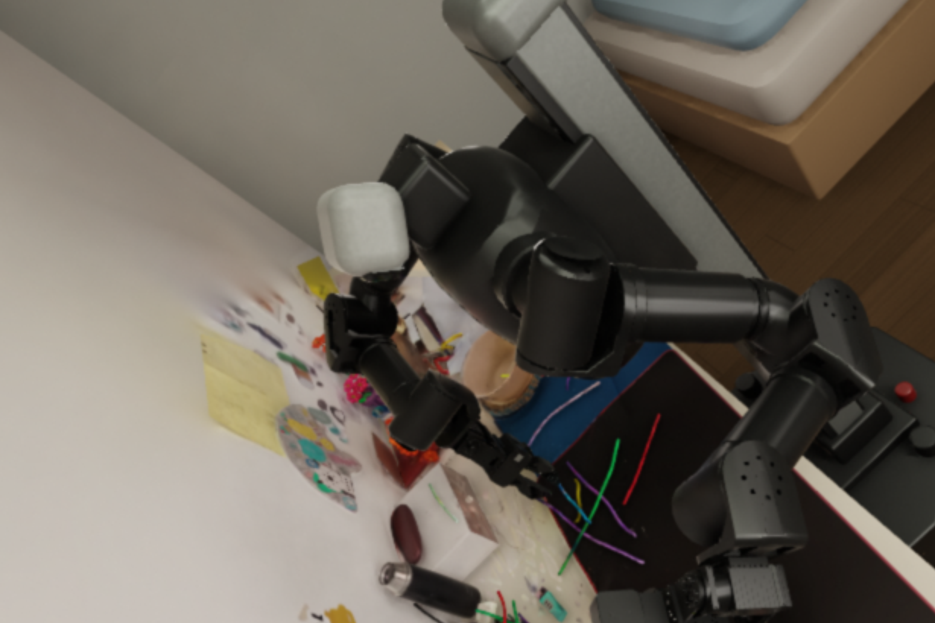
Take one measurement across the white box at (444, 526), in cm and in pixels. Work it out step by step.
True size ≈ 24.4 cm
Edge pixels: (421, 480), (468, 574)
Size in pixels = √((468 - 421)² + (574 - 480)²) = 105 px
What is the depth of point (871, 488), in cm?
143.4
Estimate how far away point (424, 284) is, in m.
2.10
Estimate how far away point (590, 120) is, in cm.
81.6
